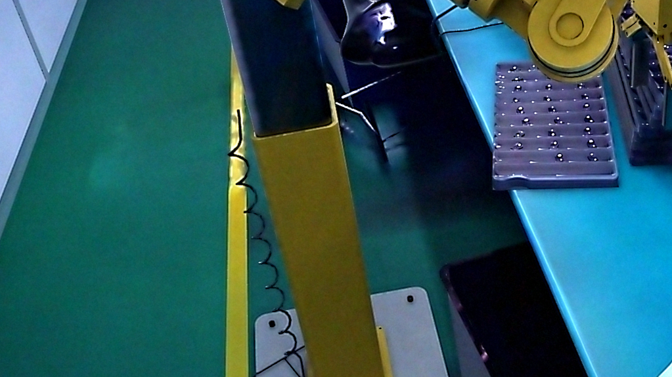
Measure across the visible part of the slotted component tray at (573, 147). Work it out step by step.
Physical size ≈ 18.8 cm
Opposite edges: (493, 125), (610, 123)
Apparent size = √((610 − 493)² + (125 − 123)²) = 117 px
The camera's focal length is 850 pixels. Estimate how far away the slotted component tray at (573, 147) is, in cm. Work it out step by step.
Distance from the camera = focal length × physical size ÷ apparent size = 850 × 18.8 ÷ 117 = 136.6 cm
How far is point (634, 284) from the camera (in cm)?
111.1
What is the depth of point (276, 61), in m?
1.434
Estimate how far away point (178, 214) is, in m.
2.629
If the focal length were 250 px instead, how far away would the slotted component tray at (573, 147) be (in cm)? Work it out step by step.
Distance from the camera = focal length × physical size ÷ apparent size = 250 × 18.8 ÷ 117 = 40.2 cm
